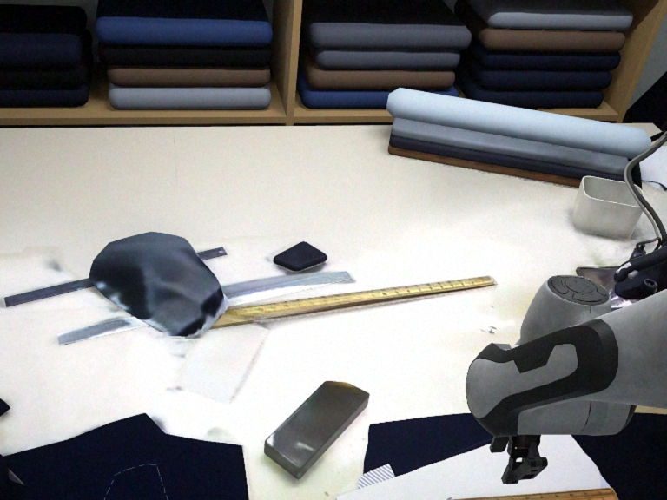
the dark grey block at pixel (x=300, y=453) z distance from camera: 1.09 metres
farther from viewpoint the long wooden ruler at pixel (x=268, y=311) vs the off-white tub at pixel (x=619, y=206): the off-white tub
the flat black block at pixel (x=303, y=258) depth from viewpoint: 1.49 metres
3D dist the dark grey ruler at pixel (x=32, y=293) to the dark grey block at pixel (x=300, y=453): 0.63 metres
distance from camera to the dark grey ruler at pixel (x=32, y=293): 1.34 metres
camera-to-point at (x=126, y=113) distance: 1.93 metres
depth to the point at (x=474, y=17): 2.11 metres
